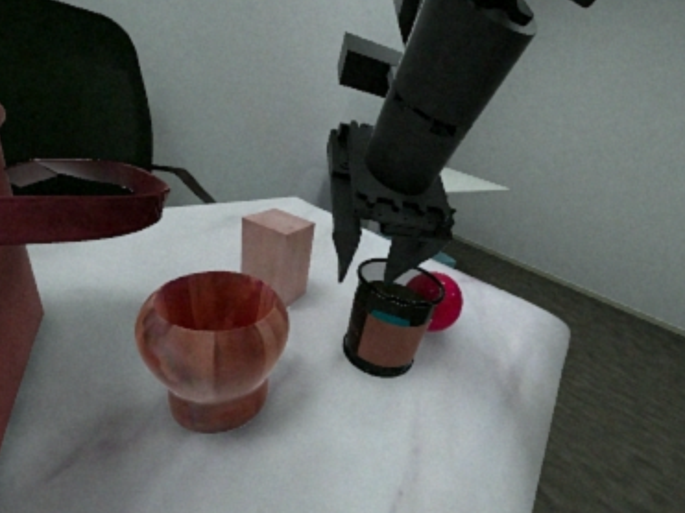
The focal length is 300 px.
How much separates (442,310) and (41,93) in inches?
43.52

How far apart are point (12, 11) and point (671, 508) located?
2434 millimetres

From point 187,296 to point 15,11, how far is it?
1.051 m

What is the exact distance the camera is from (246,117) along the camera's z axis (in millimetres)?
1421

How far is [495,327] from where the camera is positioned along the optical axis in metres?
0.424

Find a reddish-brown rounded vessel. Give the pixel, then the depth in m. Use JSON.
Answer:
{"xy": [196, 357], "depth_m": 0.174}

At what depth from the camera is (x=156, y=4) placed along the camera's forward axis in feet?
3.553

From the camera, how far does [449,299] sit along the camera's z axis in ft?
1.134

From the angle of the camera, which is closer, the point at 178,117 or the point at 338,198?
the point at 338,198

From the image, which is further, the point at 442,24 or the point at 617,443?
the point at 617,443

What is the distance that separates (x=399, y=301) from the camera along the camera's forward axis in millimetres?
252

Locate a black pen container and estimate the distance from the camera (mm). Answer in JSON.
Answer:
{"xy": [368, 342], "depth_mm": 284}

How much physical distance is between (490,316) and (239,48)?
4.468ft

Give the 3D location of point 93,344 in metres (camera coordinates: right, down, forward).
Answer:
(-0.217, 0.083, 0.279)

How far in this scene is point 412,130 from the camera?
0.606 ft

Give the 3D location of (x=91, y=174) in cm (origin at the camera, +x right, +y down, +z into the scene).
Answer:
(-18.9, -5.8, 26.1)

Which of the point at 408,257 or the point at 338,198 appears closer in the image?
the point at 338,198

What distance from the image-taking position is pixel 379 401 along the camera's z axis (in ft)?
0.873

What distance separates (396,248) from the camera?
282mm
